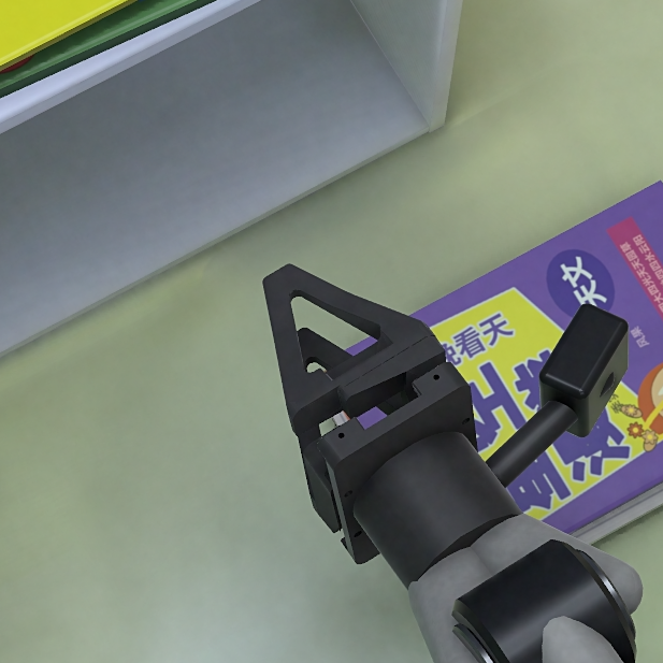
Question: Work out how far pixel [63, 133] is from the camera's viewpoint. Use centimetres.
Answer: It's 126.8 centimeters away.

Question: Work out how far pixel [85, 137] is from the camera's viewpoint. Use centimetres.
Answer: It's 126.7 centimeters away.

Question: Work out how far pixel [444, 41] is from the camera's viewpoint. Use centimetres.
Answer: It's 116.5 centimeters away.

Question: Work out how far pixel [607, 461] is from the camera's viewpoint. Use centimetres.
Answer: It's 119.7 centimeters away.

Question: Work out how far pixel [588, 498] is from the camera's viewpoint. Use centimetres.
Answer: It's 119.1 centimeters away.

Question: Work out how far pixel [361, 46] is from the camera's viewpoint. Use centimetres.
Answer: It's 128.5 centimeters away.

Question: please estimate depth for pixel [412, 380]
Use centimetres.
Answer: 93.1 centimeters from the camera.

